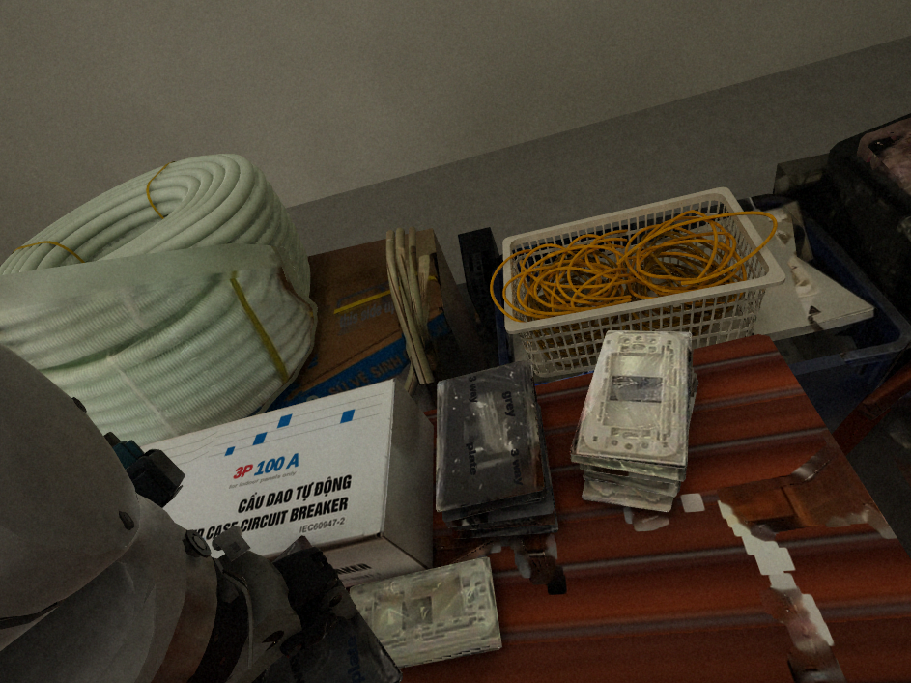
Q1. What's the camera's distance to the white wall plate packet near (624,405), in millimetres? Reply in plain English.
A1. Roughly 378 mm.

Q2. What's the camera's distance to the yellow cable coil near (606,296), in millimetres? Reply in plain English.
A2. Roughly 774 mm.

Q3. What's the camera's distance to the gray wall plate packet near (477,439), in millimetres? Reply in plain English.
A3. Roughly 399 mm.

